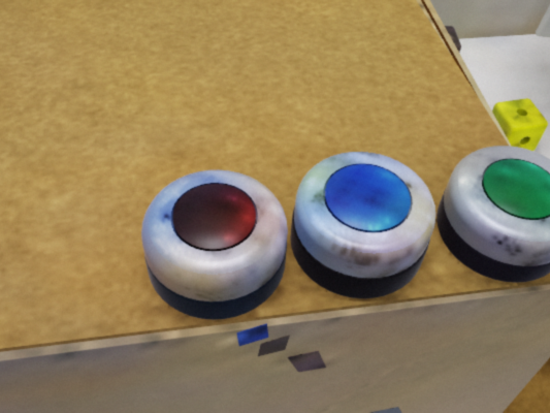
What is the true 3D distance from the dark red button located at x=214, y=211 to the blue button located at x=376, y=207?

approximately 0.078 m

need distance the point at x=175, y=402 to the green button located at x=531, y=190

approximately 0.227 m

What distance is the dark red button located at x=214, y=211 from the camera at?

approximately 0.289 m

